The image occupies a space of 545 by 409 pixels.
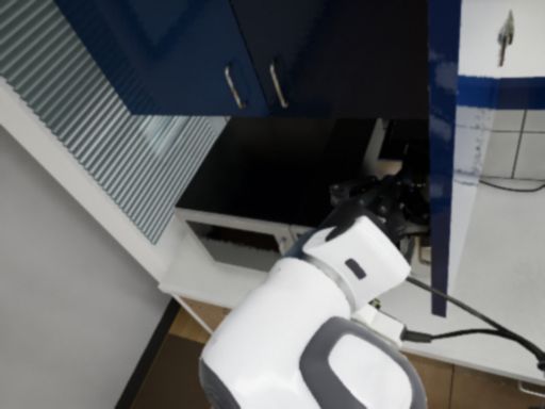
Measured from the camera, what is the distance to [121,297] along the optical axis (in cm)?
202.8

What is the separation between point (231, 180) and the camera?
4.053 ft

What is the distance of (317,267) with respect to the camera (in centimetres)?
37.1

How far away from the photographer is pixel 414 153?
105.7 cm

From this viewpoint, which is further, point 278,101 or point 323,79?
point 278,101

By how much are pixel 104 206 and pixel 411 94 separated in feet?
3.078

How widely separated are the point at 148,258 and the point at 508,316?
115.3cm

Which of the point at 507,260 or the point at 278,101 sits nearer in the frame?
the point at 278,101

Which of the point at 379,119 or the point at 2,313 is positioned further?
the point at 2,313

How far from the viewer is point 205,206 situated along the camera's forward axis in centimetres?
119.6

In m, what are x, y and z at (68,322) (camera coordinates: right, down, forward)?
(-0.859, 0.496, 1.768)

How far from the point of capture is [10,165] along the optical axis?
1.480 meters

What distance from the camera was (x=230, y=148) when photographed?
1334 millimetres

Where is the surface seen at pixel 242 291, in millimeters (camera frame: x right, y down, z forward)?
(-100, 286, 1383)

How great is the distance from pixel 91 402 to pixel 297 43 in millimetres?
1871

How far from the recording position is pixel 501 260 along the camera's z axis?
3.929 ft

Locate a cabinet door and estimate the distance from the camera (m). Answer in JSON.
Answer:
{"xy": [468, 59], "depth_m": 0.325}

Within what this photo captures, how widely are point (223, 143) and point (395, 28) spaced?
0.759 metres
